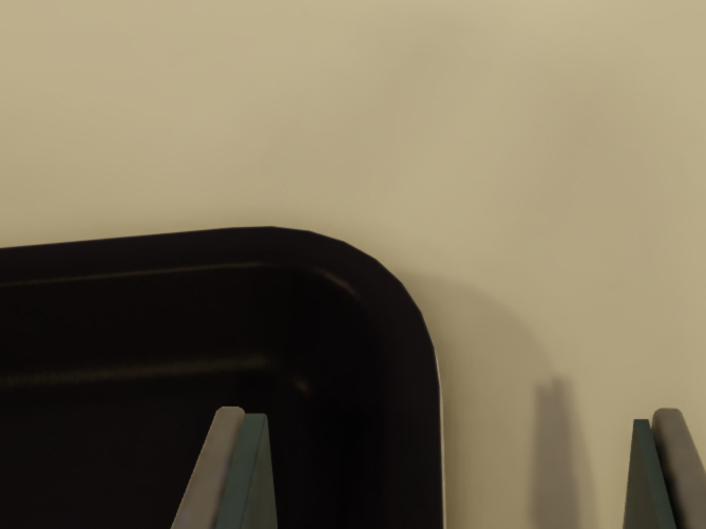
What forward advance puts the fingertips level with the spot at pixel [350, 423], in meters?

0.044 meters from the fingertips.

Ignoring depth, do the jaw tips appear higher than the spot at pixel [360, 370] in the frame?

No.

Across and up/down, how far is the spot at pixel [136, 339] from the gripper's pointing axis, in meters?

To line the gripper up with the spot at pixel [136, 339] in its own frame, it should move 0.063 meters to the left and 0.021 meters down.

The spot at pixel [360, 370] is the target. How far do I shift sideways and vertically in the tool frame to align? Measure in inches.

Shift 0.6 inches to the left and 0.7 inches down.

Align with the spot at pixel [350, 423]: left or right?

Left for the spot at pixel [350, 423].

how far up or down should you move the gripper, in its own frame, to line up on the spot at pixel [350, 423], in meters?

It's 0.025 meters down in the gripper's frame.

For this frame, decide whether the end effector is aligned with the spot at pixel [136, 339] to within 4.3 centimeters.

no

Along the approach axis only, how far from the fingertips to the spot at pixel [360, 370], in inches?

Estimated 2.0 inches.

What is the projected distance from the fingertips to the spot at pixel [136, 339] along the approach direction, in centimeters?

Approximately 6.7 centimeters.

